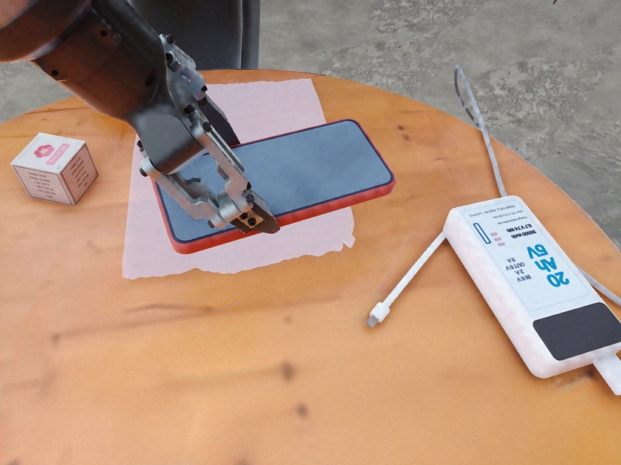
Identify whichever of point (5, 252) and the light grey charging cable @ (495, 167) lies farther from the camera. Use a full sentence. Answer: In terms of distance to the camera, between point (5, 252) and the light grey charging cable @ (495, 167) the larger belongs to the light grey charging cable @ (495, 167).
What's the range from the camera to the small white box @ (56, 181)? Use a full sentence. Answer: The photo places the small white box @ (56, 181) at a depth of 404mm.
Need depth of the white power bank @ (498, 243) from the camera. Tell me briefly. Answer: The depth of the white power bank @ (498, 243) is 379mm.
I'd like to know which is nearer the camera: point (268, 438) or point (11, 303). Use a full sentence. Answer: Of point (268, 438) and point (11, 303), the one in front from the camera's view is point (268, 438).
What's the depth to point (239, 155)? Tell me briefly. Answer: The estimated depth of point (239, 155) from the camera is 353mm.
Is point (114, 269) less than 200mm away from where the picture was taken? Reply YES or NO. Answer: NO
